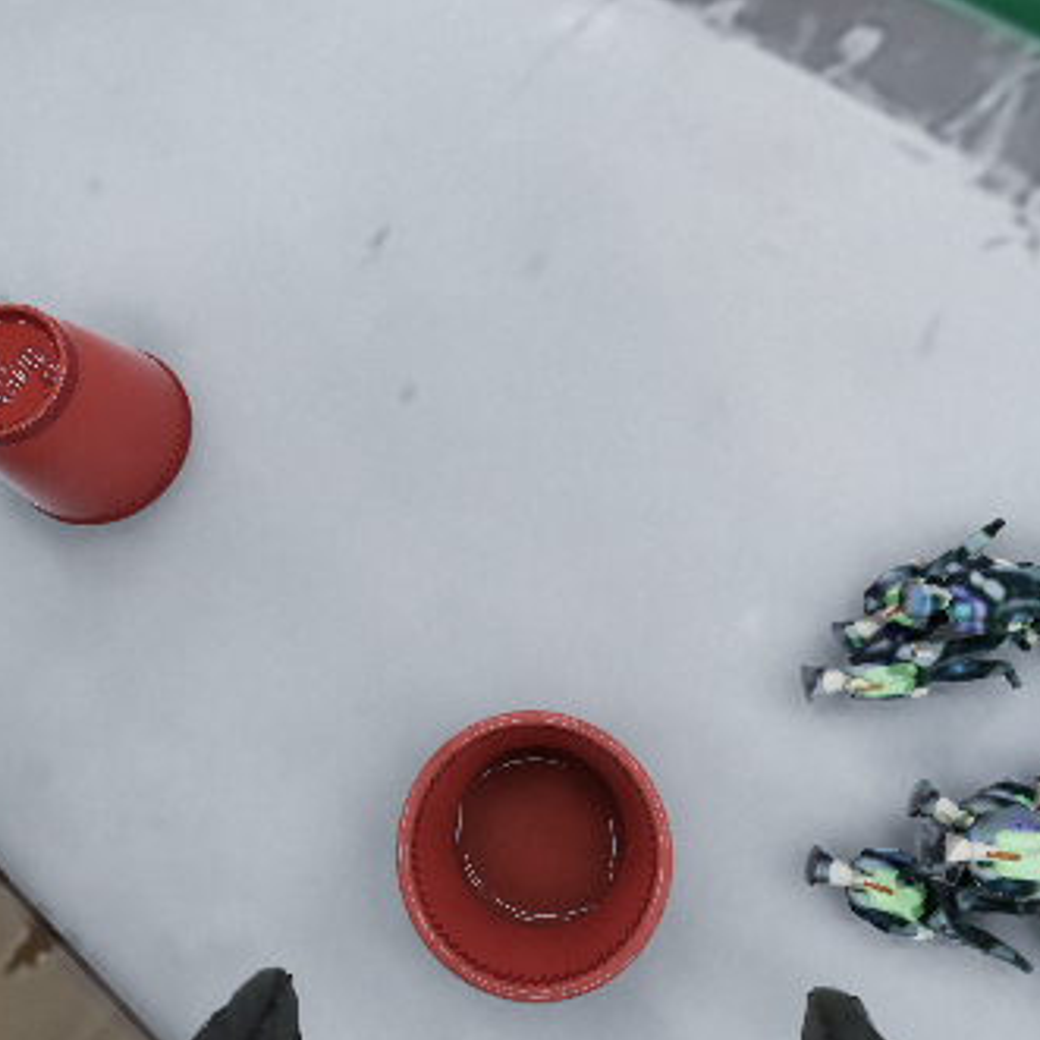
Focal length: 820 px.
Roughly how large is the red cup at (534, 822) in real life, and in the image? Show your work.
Actual size ~ 3.9 cm
Edges: (534, 710), (534, 1002)
Apparent size = 1002 - 710 = 292 px
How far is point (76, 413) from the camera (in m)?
0.140
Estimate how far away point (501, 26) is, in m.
0.183
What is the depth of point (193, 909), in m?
0.147
